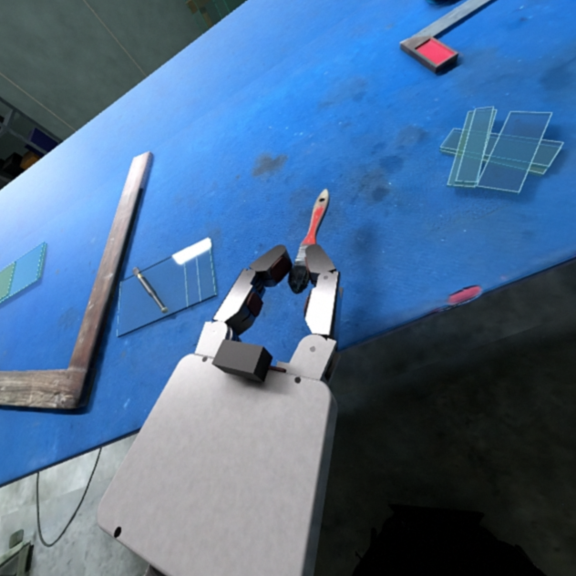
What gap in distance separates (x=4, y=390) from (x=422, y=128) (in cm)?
108.5

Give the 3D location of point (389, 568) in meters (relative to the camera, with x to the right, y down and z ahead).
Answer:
(0.278, 0.741, 0.610)

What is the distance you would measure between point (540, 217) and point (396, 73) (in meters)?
0.403

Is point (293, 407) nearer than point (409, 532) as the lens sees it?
Yes

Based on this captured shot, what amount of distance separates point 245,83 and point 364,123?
0.428 m

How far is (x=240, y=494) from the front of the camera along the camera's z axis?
153 millimetres

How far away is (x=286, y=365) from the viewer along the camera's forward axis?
0.648ft

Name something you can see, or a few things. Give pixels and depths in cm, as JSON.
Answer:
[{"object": "clear glass pane", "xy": [161, 275], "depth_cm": 52.1}, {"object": "clear glass strip", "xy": [190, 251], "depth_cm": 51.1}, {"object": "red handled brush", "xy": [321, 208], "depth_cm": 34.5}]

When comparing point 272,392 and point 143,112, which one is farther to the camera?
point 143,112

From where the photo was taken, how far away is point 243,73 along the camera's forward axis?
0.664m

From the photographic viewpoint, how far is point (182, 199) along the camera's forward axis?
0.588 metres

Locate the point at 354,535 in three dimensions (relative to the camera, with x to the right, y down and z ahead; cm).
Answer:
(26.1, 91.6, 85.9)

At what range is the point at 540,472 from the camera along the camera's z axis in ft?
2.356

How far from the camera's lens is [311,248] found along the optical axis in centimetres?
28.0

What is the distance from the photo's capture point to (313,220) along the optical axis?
1.112 ft

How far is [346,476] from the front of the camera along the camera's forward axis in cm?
92.0

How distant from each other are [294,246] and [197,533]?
1.188 feet

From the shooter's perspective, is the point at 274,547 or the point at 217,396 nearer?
the point at 274,547
